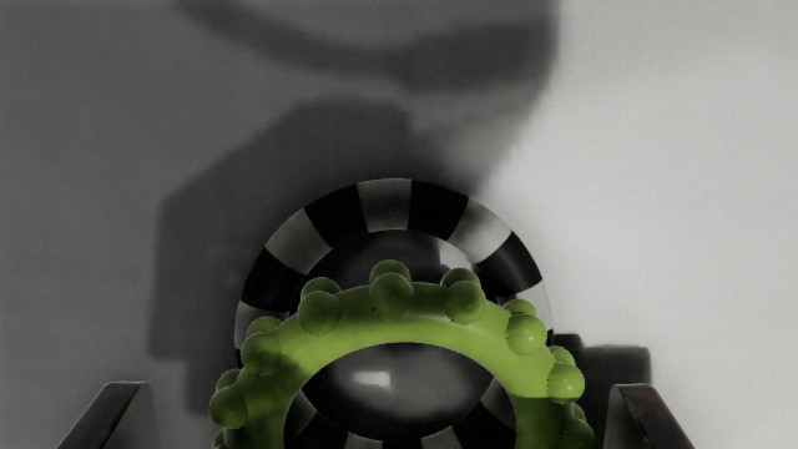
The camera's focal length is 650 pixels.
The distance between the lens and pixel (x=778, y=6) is 0.128m.
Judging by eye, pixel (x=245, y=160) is 0.126m from the camera.
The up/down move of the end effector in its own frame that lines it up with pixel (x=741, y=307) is 0.012m up.
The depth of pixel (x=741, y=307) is 0.131m.
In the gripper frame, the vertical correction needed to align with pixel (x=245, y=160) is 0.041m up.
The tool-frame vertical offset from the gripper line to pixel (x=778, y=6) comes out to 0.069m up.
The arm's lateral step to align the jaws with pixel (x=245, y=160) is 0.027m to the left.
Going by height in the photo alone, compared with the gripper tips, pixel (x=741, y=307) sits higher.
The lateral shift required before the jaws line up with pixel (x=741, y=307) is 0.073m to the right.
